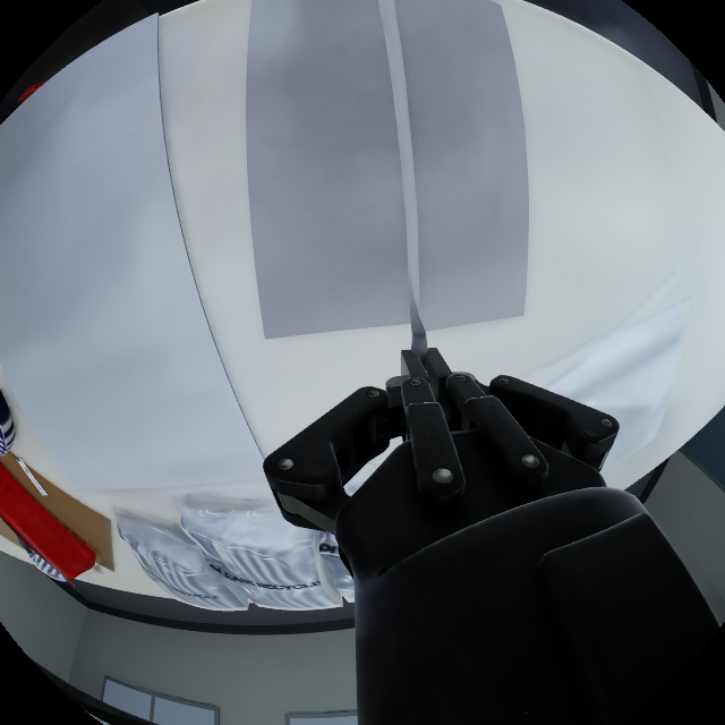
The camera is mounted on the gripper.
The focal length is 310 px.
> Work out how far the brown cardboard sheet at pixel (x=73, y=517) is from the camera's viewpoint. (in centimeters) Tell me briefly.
Estimated at 43.1 cm.
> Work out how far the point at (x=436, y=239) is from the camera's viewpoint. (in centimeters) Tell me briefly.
Estimated at 29.6 cm.
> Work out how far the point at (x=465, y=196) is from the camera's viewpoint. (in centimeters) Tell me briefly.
Estimated at 28.8 cm.
